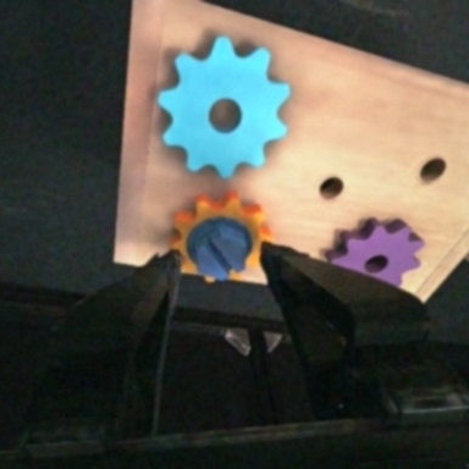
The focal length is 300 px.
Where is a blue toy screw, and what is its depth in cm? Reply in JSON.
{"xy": [216, 259], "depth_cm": 14.3}
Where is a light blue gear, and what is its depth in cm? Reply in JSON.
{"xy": [196, 84], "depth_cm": 11.1}
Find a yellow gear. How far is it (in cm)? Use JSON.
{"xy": [238, 213], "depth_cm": 14.3}
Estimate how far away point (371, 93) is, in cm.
12.5
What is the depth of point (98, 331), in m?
0.071
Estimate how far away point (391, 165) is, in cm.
14.4
